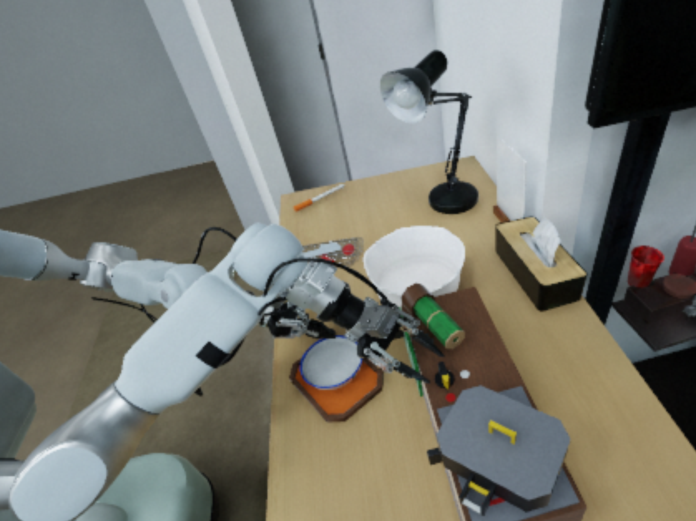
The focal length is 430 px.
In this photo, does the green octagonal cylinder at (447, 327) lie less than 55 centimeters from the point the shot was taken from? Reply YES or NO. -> NO
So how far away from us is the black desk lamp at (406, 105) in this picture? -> About 93.3 centimeters from the camera.
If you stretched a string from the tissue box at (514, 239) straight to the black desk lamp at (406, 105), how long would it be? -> Roughly 38.1 centimeters in a straight line.
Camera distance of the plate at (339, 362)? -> 87.0 centimeters from the camera.
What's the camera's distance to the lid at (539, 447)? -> It's 51.2 centimeters away.
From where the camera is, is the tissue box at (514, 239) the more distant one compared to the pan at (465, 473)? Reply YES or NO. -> YES
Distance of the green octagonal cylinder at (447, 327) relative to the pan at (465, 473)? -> About 23.7 centimeters.
